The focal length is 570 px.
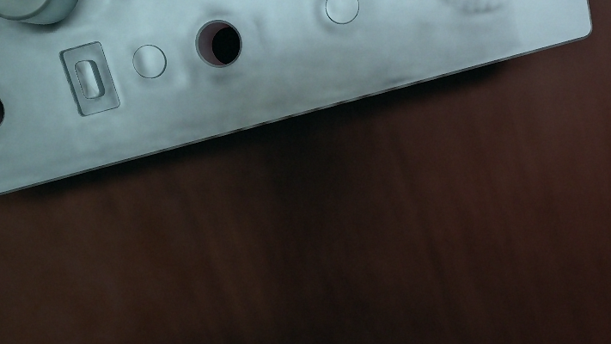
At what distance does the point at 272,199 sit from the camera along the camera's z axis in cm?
12.9

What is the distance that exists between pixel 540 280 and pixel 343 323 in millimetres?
47

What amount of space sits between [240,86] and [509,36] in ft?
0.138

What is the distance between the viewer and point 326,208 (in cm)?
13.0

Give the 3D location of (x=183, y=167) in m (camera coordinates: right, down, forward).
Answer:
(-0.027, -0.001, 0.129)

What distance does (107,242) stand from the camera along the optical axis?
132mm

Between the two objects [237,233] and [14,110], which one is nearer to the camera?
[14,110]

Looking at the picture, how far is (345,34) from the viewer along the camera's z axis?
0.088 m

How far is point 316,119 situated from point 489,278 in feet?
0.178

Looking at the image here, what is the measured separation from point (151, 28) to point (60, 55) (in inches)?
0.59

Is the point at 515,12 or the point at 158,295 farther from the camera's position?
the point at 158,295

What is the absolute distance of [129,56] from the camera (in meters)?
0.089

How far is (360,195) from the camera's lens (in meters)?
0.129

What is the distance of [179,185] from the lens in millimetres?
129

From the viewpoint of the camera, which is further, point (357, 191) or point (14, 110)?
point (357, 191)

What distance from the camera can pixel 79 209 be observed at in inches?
5.15

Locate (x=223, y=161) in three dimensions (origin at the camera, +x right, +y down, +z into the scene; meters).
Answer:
(-0.018, -0.002, 0.128)

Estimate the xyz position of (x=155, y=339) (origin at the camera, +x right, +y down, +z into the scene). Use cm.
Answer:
(-3.6, 4.0, 13.6)

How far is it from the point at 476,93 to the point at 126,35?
0.242 feet

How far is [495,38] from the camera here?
87 millimetres

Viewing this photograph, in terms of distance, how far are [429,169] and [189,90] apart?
60mm
